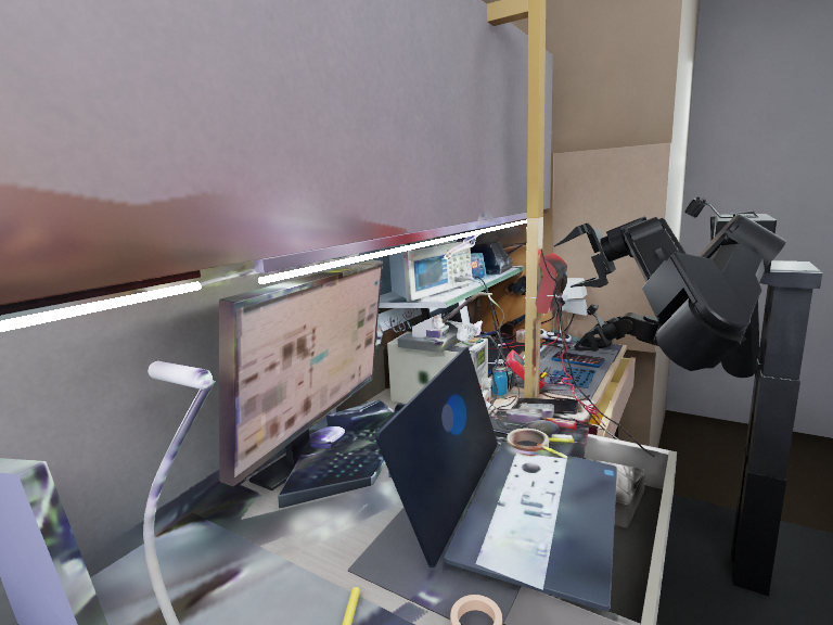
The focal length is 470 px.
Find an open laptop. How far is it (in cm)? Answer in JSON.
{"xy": [554, 501], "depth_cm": 87.9}
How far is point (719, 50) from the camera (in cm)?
232.6
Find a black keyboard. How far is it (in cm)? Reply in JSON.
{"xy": [361, 450], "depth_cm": 109.7}
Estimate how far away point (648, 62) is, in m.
1.575
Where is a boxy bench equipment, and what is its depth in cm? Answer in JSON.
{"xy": [410, 341], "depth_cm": 129.2}
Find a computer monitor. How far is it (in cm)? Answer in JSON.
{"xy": [271, 341], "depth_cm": 83.3}
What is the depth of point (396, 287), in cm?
136.4
